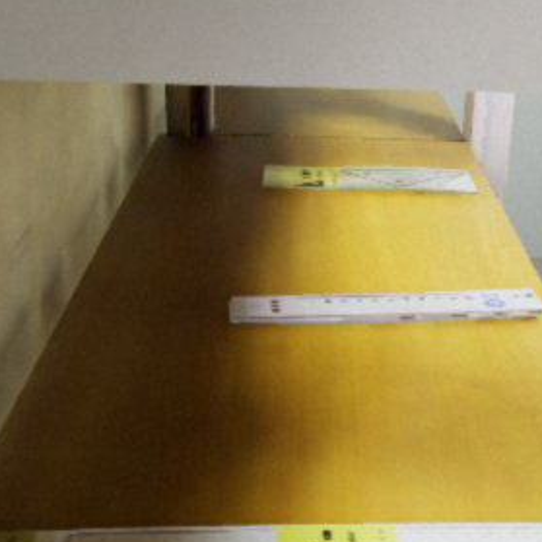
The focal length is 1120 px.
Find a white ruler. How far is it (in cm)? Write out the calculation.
Pixel: (521, 298)
Edge pixels: (233, 309), (539, 300)
Size in pixels = sqrt((539 - 233)^2 + (309 - 300)^2) = 306 px
True size ≈ 19.4 cm
Distance from the camera = focal length * true size / size in pixels = 1120 * 19.4 / 306 = 71.0 cm
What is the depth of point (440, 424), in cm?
56.9
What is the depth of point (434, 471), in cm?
52.6
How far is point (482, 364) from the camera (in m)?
0.64
